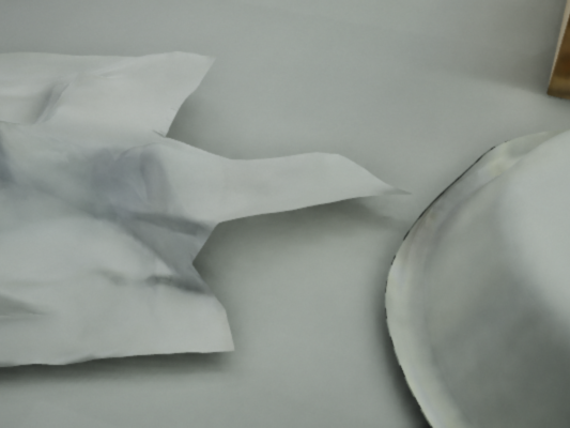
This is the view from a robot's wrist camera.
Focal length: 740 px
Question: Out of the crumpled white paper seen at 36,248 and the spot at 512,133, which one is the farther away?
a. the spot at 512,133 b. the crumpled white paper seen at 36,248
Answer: a

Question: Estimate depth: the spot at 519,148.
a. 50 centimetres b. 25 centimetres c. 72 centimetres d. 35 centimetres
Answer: b

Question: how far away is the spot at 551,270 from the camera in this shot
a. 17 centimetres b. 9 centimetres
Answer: a

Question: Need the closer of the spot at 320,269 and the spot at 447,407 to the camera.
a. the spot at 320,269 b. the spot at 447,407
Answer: b

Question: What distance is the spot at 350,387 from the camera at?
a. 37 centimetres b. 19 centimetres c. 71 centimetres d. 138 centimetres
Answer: b

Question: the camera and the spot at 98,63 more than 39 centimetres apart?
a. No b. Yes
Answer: a

